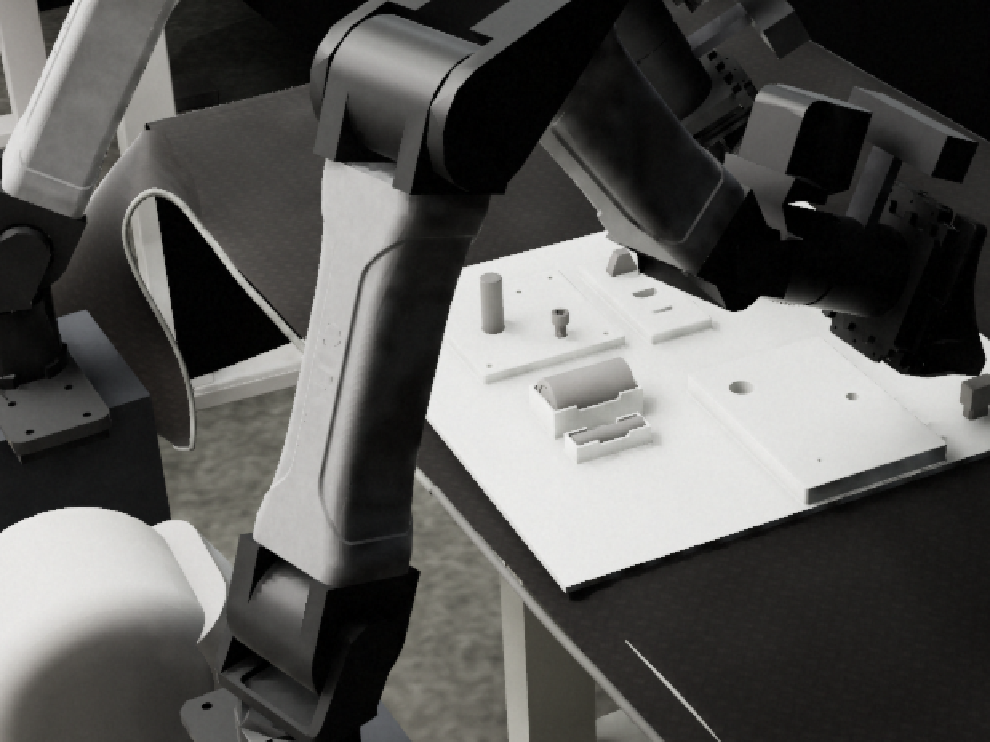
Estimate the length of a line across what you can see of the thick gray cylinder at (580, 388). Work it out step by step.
True span ≈ 6.0 cm
Edges: (544, 398), (631, 374)
Apparent span = sqrt((631 - 544)^2 + (398 - 374)^2) = 90 px
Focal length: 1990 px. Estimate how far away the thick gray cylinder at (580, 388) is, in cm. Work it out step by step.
Distance from the camera = focal length * true span / apparent span = 1990 * 6.0 / 90 = 132.7 cm
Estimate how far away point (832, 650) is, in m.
1.131
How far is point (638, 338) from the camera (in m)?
1.412
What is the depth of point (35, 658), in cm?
115.8
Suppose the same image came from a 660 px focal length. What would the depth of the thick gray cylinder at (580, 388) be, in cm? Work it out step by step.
Distance from the camera = focal length * true span / apparent span = 660 * 6.0 / 90 = 44.0 cm
